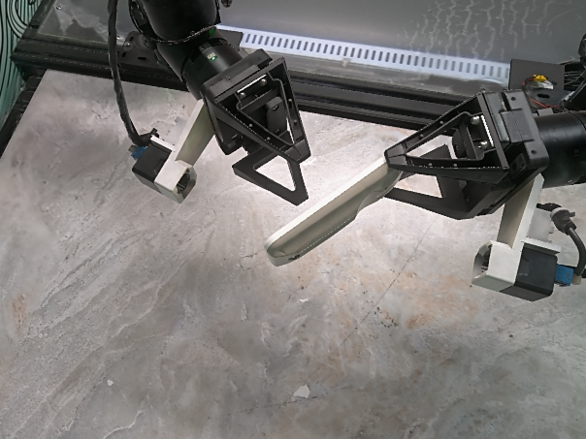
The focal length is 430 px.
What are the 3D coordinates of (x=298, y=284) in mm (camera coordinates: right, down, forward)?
(4, 87, 578)

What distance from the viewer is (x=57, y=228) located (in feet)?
2.010

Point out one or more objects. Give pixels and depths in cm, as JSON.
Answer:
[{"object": "remote control", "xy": [295, 230], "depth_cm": 32.9}]

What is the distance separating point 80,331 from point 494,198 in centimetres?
51.7

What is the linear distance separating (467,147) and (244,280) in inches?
13.33

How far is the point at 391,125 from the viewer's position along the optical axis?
68.8 cm

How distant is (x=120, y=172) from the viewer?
0.644 m

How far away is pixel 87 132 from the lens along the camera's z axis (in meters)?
0.672

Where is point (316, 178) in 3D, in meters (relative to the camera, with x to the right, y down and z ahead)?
(0.031, -0.059, 0.634)

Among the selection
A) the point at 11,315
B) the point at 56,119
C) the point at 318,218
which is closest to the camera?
the point at 318,218

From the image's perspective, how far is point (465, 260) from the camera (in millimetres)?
588

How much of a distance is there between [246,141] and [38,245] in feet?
1.290

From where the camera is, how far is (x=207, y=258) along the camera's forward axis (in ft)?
1.945

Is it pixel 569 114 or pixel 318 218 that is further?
pixel 569 114

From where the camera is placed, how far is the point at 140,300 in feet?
1.878

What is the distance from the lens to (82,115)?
26.92 inches

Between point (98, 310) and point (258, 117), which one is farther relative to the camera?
point (98, 310)

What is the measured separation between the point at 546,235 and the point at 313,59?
0.478 m
